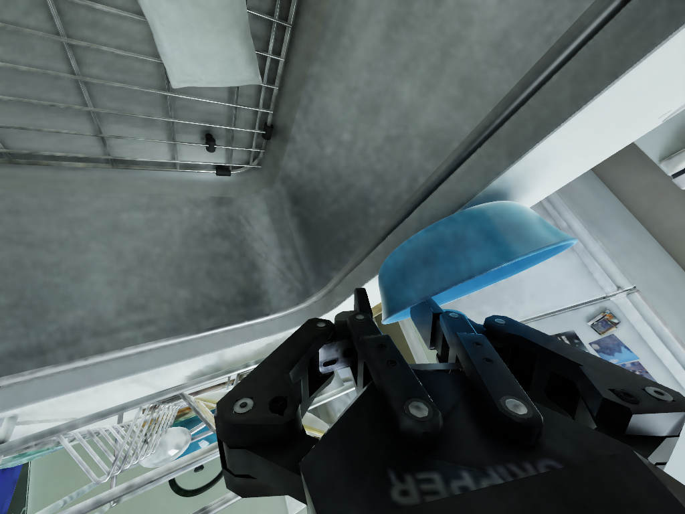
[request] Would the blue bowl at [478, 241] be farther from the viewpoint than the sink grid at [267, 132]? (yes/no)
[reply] no
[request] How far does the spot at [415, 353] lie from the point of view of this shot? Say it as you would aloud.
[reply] one thousand four hundred seventy-three millimetres
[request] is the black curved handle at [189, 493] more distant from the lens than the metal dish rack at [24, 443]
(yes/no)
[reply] yes
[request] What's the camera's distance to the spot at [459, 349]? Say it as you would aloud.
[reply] ninety-three millimetres
